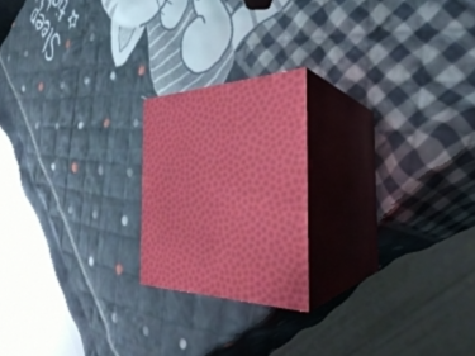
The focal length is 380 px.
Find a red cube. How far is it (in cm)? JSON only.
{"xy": [274, 180], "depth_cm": 16.2}
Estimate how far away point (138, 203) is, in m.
0.35
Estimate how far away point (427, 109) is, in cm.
22.8
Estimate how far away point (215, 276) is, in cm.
17.4
